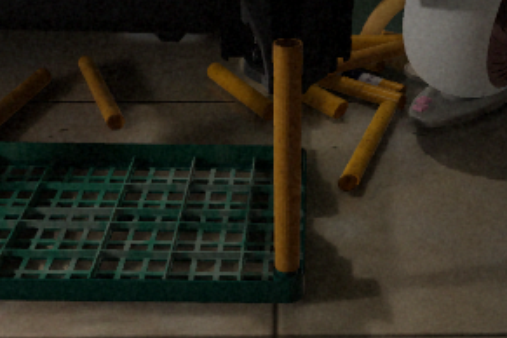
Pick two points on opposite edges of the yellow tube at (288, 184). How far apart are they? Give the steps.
Real size ≈ 17.6 cm
Opposite edges: (288, 38), (288, 271)
Size in the image = 271 - 38 = 233 px
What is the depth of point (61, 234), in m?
0.71
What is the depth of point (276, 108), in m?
0.56
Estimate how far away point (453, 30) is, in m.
0.81
